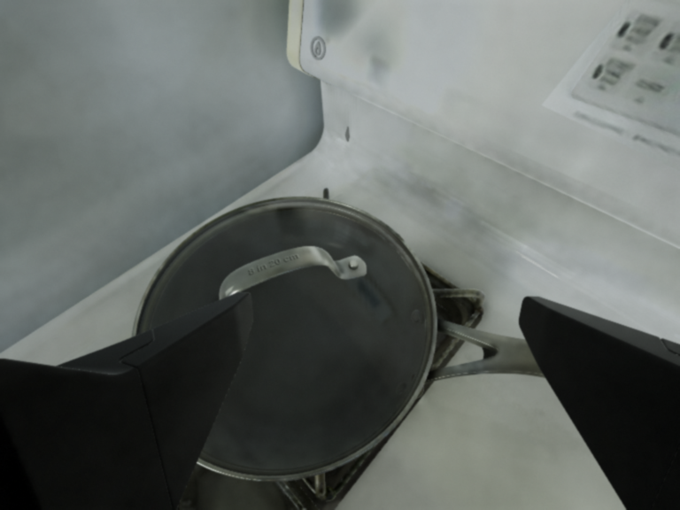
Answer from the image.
Between the point at <419, 156> and the point at <394, 87>, the one more in the foreground is the point at <394, 87>.
In camera coordinates, the stove grate at <436, 292> has a depth of 30 centimeters.
The z-distance from the camera to the frying pan at <521, 362> is 20 centimeters.
Measured from the camera, the point at <104, 281> is 38 centimeters away.
The estimated depth of the point at <469, 116> from the camera is 26 centimeters.
The point at <320, 46> and the point at <416, 56> differ in depth, and the closer of them is the point at <416, 56>.
Between the frying pan at <521, 362> and the stove grate at <436, 292>, the distance is 11 centimeters.
The point at <342, 266> sits 23 centimeters from the camera.
